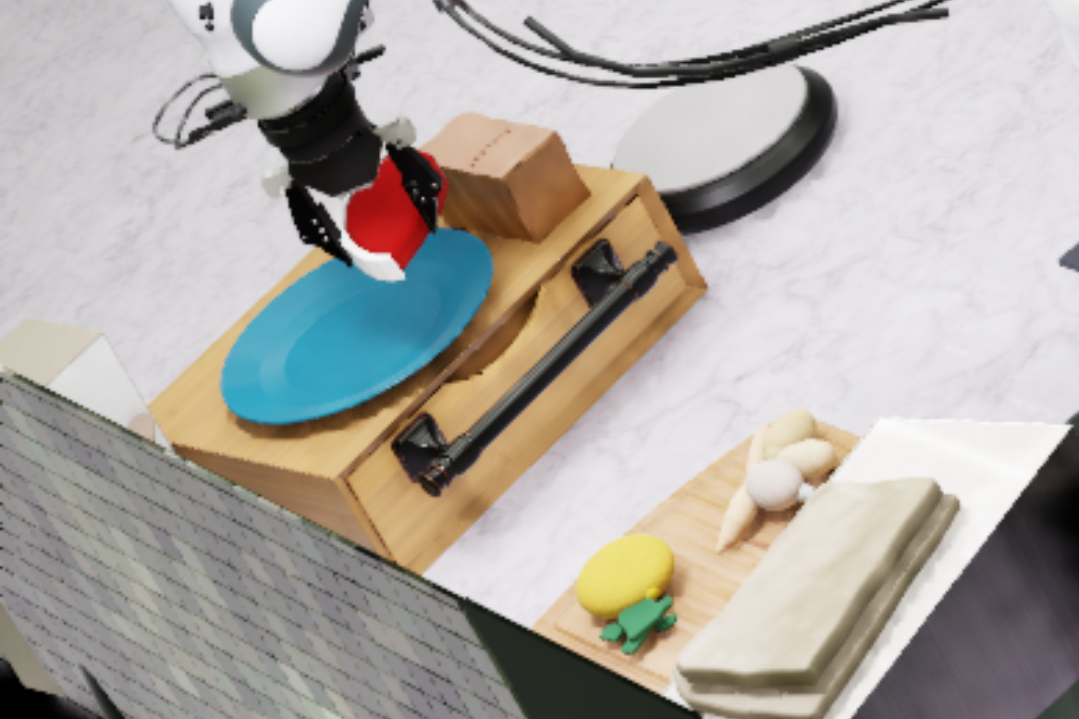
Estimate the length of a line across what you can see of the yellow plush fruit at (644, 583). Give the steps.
Actual size ≈ 7.4 cm
Edge pixels: (593, 615), (673, 566)
Size in the image = √((673 - 593)² + (615 - 566)²) = 94 px
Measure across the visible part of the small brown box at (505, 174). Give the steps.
Actual size ≈ 9.6 cm
Edge pixels: (493, 233), (516, 122)
Size in the image = √((516 - 493)² + (233 - 122)²) = 113 px
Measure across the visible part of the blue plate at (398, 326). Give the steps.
Actual size ≈ 25.9 cm
Edge pixels: (225, 405), (487, 247)
Size in the image = √((487 - 225)² + (405 - 247)²) = 306 px
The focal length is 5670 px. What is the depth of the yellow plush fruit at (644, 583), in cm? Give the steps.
Depth = focal length · actual size / size in the image = 5670 · 7.4 / 94 = 446.4 cm
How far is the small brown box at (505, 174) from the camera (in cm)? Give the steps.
Depth = focal length · actual size / size in the image = 5670 · 9.6 / 113 = 481.7 cm
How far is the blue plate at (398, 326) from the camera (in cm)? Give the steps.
Depth = focal length · actual size / size in the image = 5670 · 25.9 / 306 = 479.9 cm
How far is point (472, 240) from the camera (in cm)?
480.8
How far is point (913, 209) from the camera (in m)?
4.83
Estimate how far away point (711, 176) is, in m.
4.93
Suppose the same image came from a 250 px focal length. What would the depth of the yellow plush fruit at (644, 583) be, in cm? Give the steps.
Depth = focal length · actual size / size in the image = 250 · 7.4 / 94 = 19.7 cm
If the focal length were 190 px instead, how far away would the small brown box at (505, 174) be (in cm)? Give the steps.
Depth = focal length · actual size / size in the image = 190 · 9.6 / 113 = 16.1 cm
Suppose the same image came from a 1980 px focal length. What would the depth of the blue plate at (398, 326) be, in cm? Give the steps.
Depth = focal length · actual size / size in the image = 1980 · 25.9 / 306 = 167.6 cm
